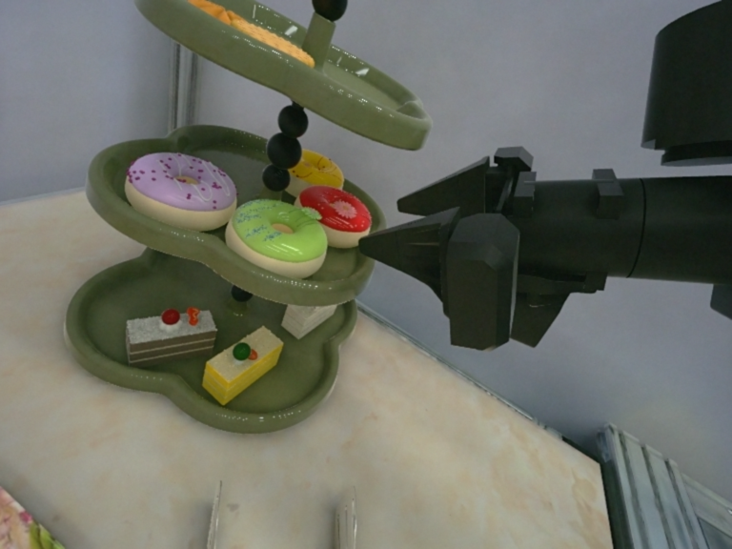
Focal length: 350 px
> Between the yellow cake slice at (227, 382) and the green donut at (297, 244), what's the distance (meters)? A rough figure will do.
approximately 0.13 meters
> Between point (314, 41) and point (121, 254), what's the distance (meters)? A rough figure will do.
approximately 0.31 meters
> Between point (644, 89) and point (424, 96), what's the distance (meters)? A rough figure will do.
approximately 0.20 meters
